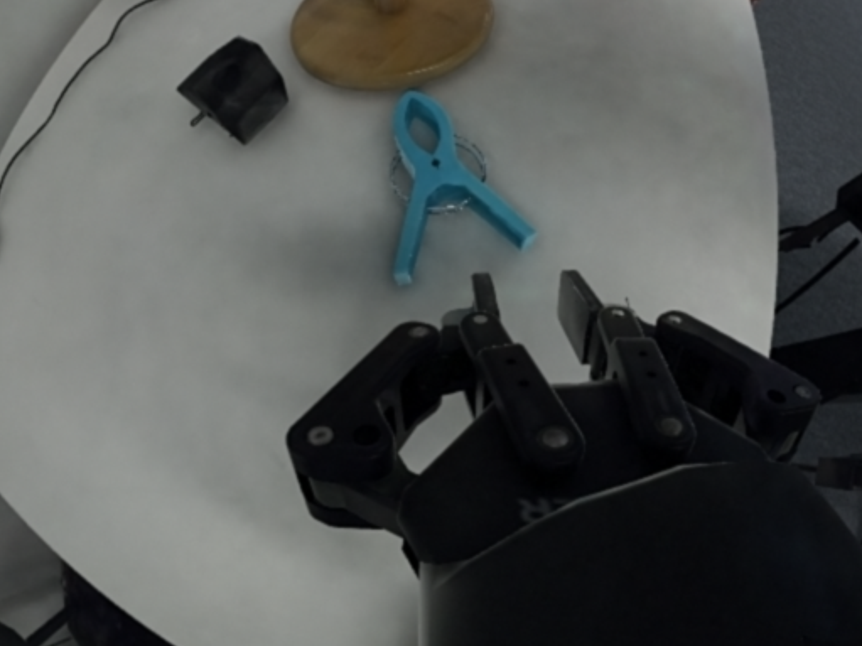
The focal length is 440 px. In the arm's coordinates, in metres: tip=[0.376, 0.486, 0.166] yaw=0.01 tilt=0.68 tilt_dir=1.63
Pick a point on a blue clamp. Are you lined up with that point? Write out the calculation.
Blue clamp: at (425, 177)
Where the gripper would land, going straight down: (505, 322)
Offset right in the image ≈ -0.041 m
Offset up in the image ≈ 0.079 m
Image right, in the arm's axes = (cos(yaw), sin(yaw)) = (cos(0.01), sin(0.01)) = (1.000, 0.010)
Image up, in the arm's axes = (-sin(yaw), cos(yaw)) = (-0.010, 1.000)
Move = offset right · image right + offset up · image up = -0.041 · (1.000, 0.010) + 0.079 · (-0.010, 1.000) = (-0.042, 0.079) m
New position = tip + move = (0.376, 0.486) + (-0.042, 0.079) = (0.334, 0.565) m
Length of the move = √((-0.042)² + 0.079²) = 0.089 m
Lined up (within 0.02 m)? 0.089 ≥ 0.02, so no
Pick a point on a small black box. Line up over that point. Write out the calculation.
Small black box: at (238, 75)
Where the gripper would land, going straight down: (505, 322)
Offset right in the image ≈ -0.158 m
Offset up in the image ≈ 0.157 m
Image right, in the arm's axes = (cos(yaw), sin(yaw)) = (cos(0.01), sin(0.01)) = (1.000, 0.010)
Image up, in the arm's axes = (-sin(yaw), cos(yaw)) = (-0.010, 1.000)
Move = offset right · image right + offset up · image up = -0.158 · (1.000, 0.010) + 0.157 · (-0.010, 1.000) = (-0.160, 0.155) m
New position = tip + move = (0.376, 0.486) + (-0.160, 0.155) = (0.216, 0.641) m
Length of the move = √((-0.160)² + 0.155²) = 0.223 m
Lined up already (within 0.02 m)? 0.223 ≥ 0.02, so no
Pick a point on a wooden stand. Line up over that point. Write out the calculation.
Wooden stand: at (373, 9)
Where the gripper would land, going straight down: (505, 322)
Offset right in the image ≈ -0.079 m
Offset up in the image ≈ 0.244 m
Image right, in the arm's axes = (cos(yaw), sin(yaw)) = (cos(0.01), sin(0.01)) = (1.000, 0.010)
Image up, in the arm's axes = (-sin(yaw), cos(yaw)) = (-0.010, 1.000)
Move = offset right · image right + offset up · image up = -0.079 · (1.000, 0.010) + 0.244 · (-0.010, 1.000) = (-0.081, 0.243) m
New position = tip + move = (0.376, 0.486) + (-0.081, 0.243) = (0.295, 0.729) m
Length of the move = √((-0.081)² + 0.243²) = 0.256 m
Lined up already (within 0.02 m)? 0.256 ≥ 0.02, so no
